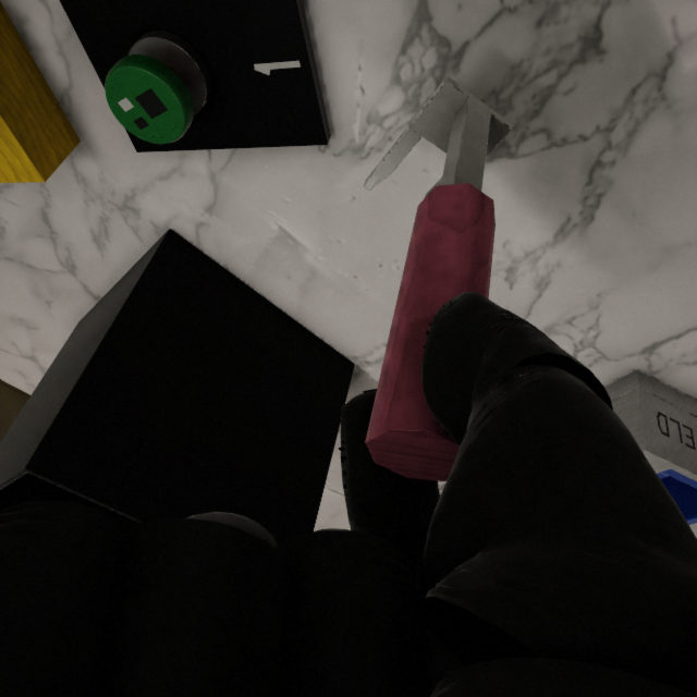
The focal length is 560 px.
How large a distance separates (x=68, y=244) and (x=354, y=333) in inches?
7.03

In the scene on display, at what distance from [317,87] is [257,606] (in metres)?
0.210

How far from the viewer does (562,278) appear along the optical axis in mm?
276

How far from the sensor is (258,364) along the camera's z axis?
31.4cm

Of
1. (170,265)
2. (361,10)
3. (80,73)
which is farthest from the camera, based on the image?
(170,265)

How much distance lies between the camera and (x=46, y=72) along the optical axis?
0.245 metres

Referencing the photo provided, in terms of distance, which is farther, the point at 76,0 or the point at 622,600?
the point at 76,0

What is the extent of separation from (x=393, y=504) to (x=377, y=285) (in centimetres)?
20.4

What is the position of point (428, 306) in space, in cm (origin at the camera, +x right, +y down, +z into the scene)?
(1.6, -0.9, 11.5)

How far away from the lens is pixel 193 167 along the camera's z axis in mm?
270

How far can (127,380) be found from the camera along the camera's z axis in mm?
259

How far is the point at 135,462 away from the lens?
249 millimetres

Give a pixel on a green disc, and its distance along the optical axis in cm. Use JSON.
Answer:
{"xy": [158, 72], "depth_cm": 19.9}

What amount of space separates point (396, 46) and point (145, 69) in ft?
0.296

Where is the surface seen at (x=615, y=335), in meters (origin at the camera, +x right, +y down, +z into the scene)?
(0.142, -0.007, 0.300)

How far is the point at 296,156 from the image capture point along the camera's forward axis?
0.253m

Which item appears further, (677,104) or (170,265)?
(170,265)

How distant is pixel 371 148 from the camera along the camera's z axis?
242 mm
